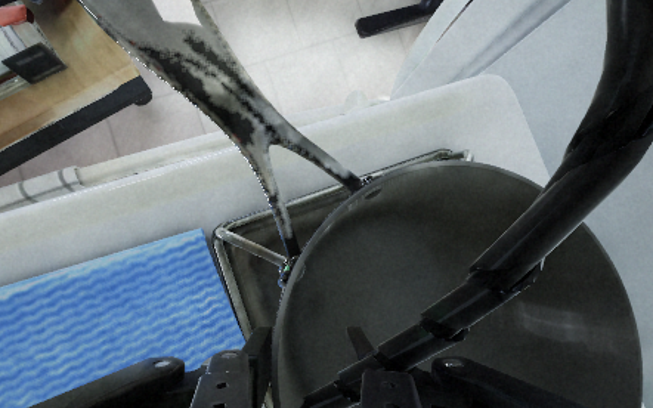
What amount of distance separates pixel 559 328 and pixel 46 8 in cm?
55.0

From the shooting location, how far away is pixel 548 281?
0.186 meters

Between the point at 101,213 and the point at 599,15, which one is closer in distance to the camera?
the point at 101,213

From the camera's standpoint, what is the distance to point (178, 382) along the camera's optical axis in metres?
0.085

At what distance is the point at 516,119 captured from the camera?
0.291 m

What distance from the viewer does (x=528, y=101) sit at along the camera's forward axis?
0.322 metres

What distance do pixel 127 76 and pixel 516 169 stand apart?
419mm

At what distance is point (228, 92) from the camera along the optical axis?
0.109 m

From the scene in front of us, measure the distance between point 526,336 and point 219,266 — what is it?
211mm

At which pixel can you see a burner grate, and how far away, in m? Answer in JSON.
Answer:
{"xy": [219, 250], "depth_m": 0.224}

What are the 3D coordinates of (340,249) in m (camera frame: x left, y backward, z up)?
(-0.009, -0.208, -0.030)

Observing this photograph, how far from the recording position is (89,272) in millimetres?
204

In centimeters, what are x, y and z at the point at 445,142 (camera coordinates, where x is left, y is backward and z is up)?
(-10.4, -28.6, 5.4)

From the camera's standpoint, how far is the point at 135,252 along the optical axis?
0.695ft

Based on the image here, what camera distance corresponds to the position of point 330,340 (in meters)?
0.197

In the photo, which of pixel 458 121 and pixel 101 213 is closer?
pixel 101 213

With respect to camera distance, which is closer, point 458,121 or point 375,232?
point 375,232
